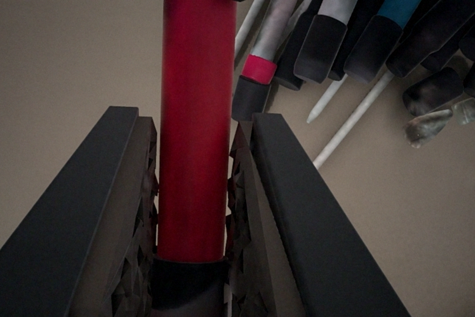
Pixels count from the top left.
- How far apart are the jaw tips and the white pen refill @ (318,165)?
A: 5.7 centimetres
B: 8.1 centimetres
C: 11.4 centimetres
- C
- How far apart are the jaw tips and the white pen barrel @ (306,62)?
A: 32.0 centimetres
B: 10.3 centimetres
C: 5.8 centimetres
D: 18.1 centimetres
- B
- How far apart are the jaw tips and the blue pen barrel @ (365,50)?
A: 6.4 centimetres
B: 3.6 centimetres
C: 11.3 centimetres
- C
- How far apart are the jaw tips and the short black cylinder @ (418,95)?
A: 12.6 centimetres
B: 3.6 centimetres
C: 6.7 centimetres
D: 23.8 centimetres
- A
- How far apart are the jaw tips and the long black cylinder @ (440,26)?
A: 5.8 centimetres
B: 12.6 centimetres
- B
